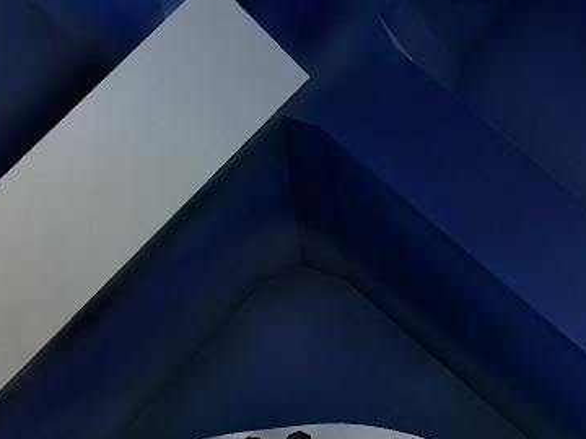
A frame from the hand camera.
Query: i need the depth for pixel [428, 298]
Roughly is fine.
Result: 17 cm
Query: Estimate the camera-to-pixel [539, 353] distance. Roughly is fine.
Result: 16 cm
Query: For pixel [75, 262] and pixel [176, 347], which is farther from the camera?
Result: pixel [176, 347]
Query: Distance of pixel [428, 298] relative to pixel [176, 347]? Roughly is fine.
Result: 3 cm
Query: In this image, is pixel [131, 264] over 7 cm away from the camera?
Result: yes
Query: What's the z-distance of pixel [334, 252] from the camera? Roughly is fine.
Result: 18 cm
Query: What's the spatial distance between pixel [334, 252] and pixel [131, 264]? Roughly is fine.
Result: 3 cm
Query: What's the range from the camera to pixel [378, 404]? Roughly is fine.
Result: 18 cm
